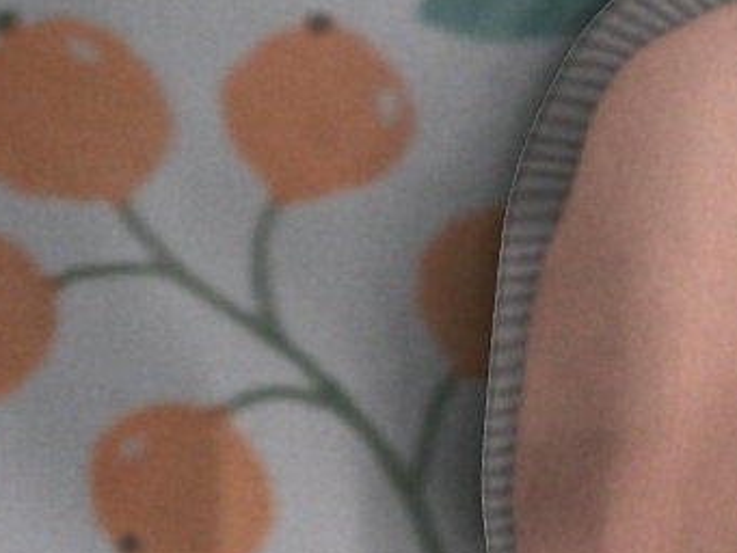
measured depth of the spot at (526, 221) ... 16.8 centimeters
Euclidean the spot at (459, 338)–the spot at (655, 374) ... 2.2 centimeters
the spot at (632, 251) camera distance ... 16.7 centimeters
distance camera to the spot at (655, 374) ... 16.9 centimeters
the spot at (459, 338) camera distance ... 17.6 centimeters
